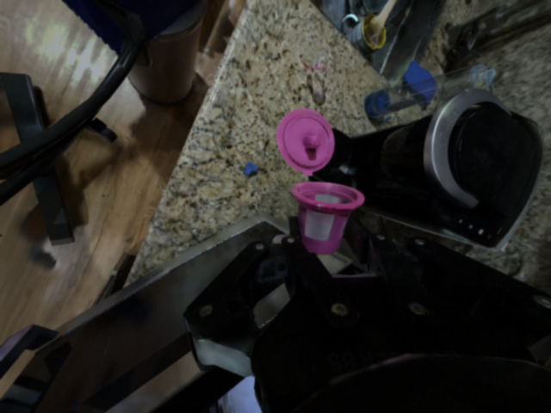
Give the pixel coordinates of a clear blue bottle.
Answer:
(410, 95)

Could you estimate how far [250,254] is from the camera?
0.361 feet

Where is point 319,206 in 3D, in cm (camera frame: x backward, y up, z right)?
(-13.5, 0.0, 2.9)

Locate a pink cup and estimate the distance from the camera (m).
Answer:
[325,227], 0.144 m

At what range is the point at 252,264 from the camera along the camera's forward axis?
0.103m

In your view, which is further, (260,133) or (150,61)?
(150,61)

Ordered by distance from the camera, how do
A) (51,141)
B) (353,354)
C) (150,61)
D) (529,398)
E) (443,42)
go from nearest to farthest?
(529,398) → (353,354) → (51,141) → (150,61) → (443,42)

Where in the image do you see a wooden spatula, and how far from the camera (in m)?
[378,25], 0.576 m

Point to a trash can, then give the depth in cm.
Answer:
(168, 51), 58.2 cm

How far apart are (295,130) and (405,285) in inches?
4.84

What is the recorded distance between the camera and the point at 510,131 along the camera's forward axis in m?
0.252

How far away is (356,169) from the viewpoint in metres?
0.496

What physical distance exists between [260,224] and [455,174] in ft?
0.930

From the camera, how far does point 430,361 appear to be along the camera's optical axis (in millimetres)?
35

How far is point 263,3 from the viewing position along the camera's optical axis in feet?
1.309

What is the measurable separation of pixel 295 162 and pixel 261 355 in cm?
13.2

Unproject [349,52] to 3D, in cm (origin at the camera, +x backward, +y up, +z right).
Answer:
(-49.4, 36.6, 17.4)

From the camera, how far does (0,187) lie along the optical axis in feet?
0.247

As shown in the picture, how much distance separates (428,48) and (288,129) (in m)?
0.733

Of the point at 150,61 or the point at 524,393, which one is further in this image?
the point at 150,61

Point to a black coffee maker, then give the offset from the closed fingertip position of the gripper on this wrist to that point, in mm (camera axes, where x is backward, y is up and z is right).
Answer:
(455, 188), offset (-74, 36, 173)

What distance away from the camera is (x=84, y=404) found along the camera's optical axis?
176mm
